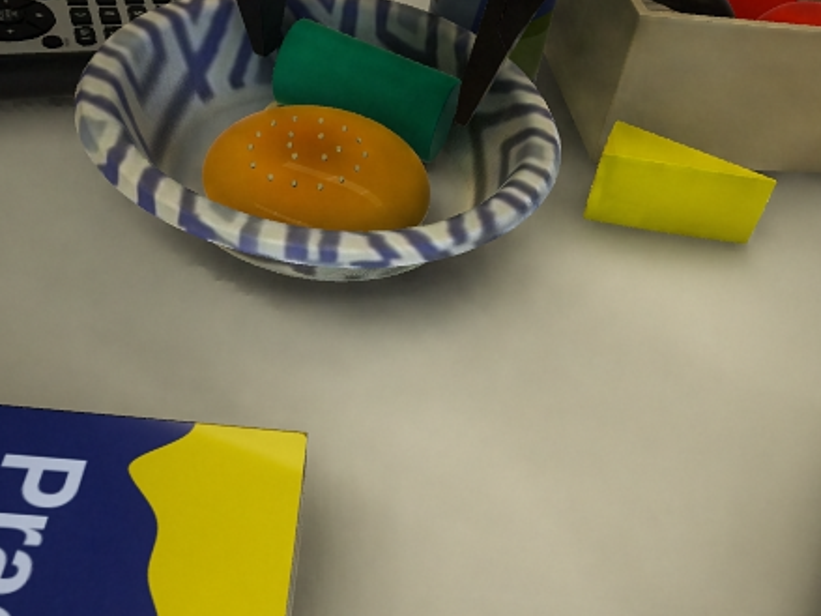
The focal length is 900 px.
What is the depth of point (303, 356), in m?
0.261
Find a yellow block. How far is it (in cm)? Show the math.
Position in the image: (689, 180)
Edges: (665, 231), (695, 150)
Apparent size = √((695 − 665)² + (231 − 150)²) = 86 px
True size ≈ 3.1 cm
Distance = focal length × true size / apparent size = 900 × 3.1 / 86 = 32.4 cm
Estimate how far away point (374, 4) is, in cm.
33.1
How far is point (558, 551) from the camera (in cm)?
23.3
